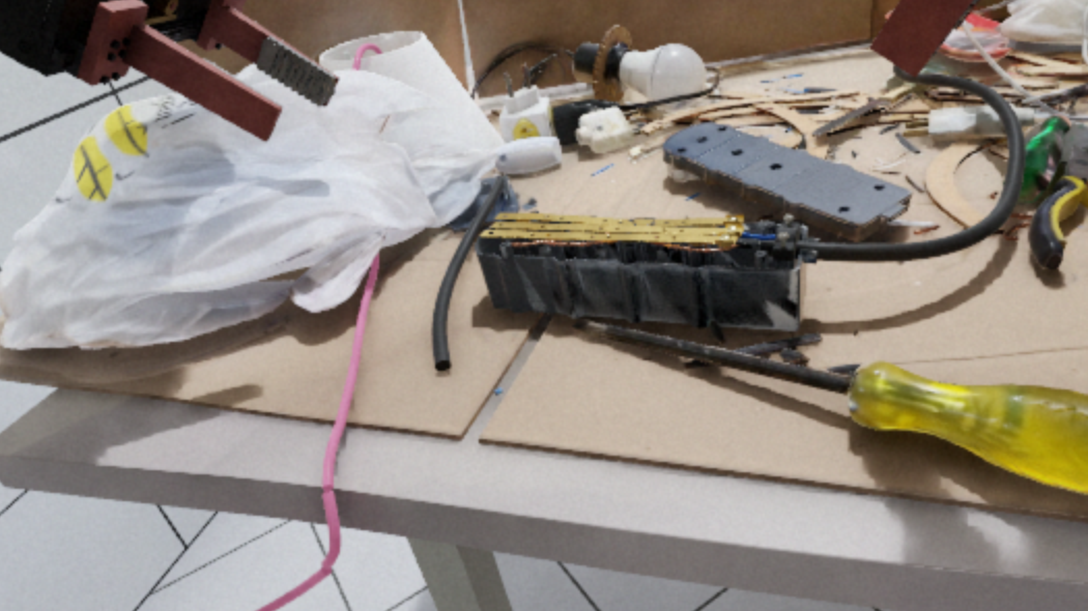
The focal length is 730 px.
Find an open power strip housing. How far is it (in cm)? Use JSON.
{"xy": [732, 278], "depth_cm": 34.2}
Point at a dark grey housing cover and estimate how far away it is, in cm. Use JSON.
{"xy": [784, 170], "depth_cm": 44.6}
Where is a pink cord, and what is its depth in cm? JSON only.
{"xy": [355, 369], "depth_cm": 36.0}
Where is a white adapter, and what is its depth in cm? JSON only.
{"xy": [514, 119], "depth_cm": 57.4}
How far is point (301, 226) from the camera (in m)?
0.41
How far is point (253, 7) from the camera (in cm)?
55.1
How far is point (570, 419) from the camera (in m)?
0.32
